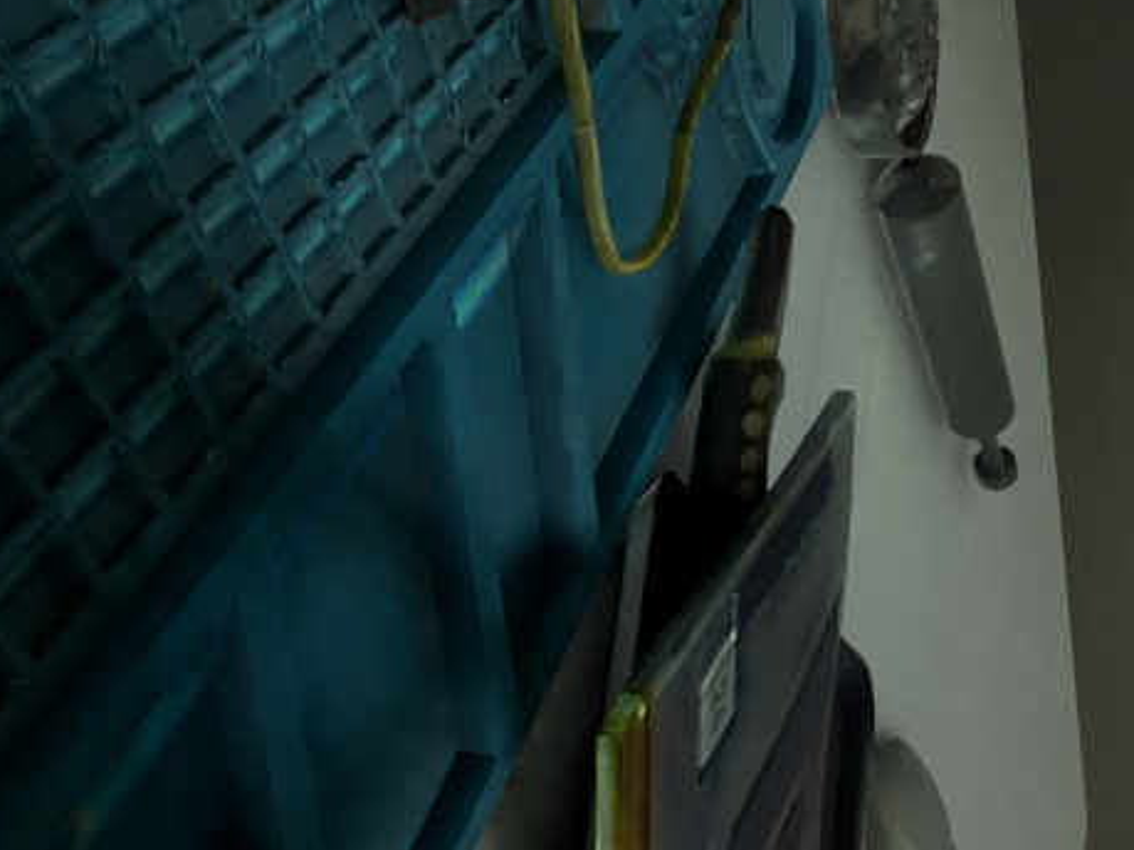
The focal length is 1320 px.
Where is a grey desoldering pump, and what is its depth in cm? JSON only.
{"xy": [945, 245], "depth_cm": 29.1}
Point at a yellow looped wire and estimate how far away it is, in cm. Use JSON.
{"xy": [668, 226], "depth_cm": 17.7}
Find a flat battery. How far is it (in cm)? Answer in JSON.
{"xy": [700, 777], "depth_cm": 14.7}
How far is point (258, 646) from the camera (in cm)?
10.0
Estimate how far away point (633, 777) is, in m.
0.127
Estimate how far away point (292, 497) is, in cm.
10.4
